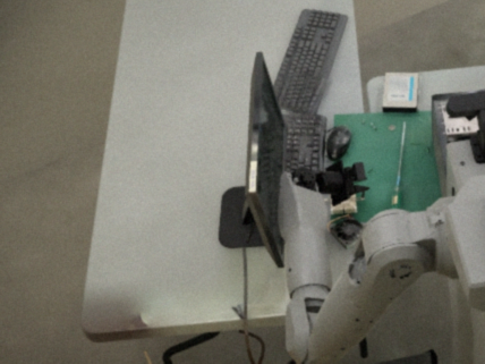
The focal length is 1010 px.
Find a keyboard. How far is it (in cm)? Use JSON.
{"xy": [299, 86], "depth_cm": 301.5}
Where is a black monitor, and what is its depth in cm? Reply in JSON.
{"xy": [273, 141], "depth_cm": 261.3}
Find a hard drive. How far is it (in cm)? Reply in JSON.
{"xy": [396, 94], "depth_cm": 296.7}
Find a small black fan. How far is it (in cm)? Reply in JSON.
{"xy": [347, 238], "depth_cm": 263.0}
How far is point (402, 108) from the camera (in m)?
2.935
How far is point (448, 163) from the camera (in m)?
1.929
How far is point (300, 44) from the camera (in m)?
3.139
